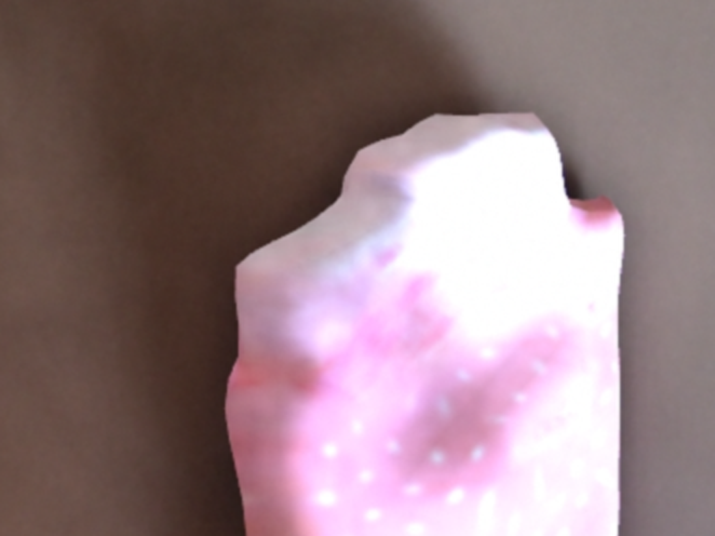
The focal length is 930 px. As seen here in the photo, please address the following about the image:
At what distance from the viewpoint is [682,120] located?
22.7 cm

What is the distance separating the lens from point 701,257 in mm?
226

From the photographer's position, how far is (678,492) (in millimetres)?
225

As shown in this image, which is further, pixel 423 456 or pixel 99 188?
pixel 99 188

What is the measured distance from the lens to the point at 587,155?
0.749 feet

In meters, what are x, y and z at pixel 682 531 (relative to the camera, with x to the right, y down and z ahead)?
(0.081, 0.066, 0.225)

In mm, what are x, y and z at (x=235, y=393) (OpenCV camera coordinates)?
(-26, 27, 199)

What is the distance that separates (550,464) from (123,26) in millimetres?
148

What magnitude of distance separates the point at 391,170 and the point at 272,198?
0.049 m

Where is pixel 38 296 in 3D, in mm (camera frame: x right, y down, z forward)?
(-79, 7, 236)

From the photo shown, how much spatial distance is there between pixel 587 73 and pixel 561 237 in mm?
46

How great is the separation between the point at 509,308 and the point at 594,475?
45 mm

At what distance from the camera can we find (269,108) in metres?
0.233

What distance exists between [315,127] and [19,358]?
9.3cm

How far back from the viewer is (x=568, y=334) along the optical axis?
211mm

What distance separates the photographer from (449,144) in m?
0.194

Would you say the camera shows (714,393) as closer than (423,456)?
No

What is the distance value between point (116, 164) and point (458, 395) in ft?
0.338

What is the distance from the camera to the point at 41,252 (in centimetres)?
23.6

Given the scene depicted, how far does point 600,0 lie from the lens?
0.752 feet

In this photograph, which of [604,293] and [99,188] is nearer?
[604,293]
